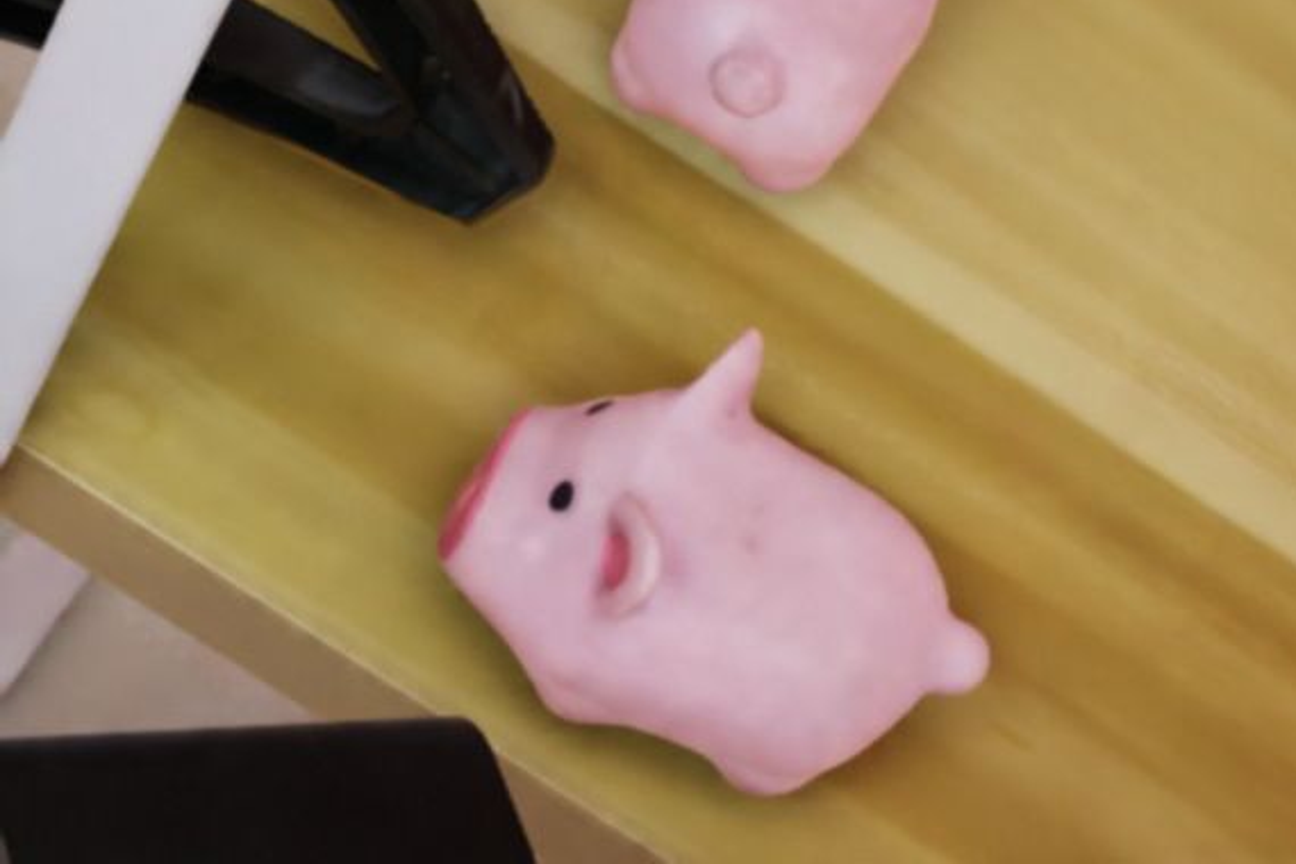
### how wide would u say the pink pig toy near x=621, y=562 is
1.4 inches.

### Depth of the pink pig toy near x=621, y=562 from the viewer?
12.8 inches.

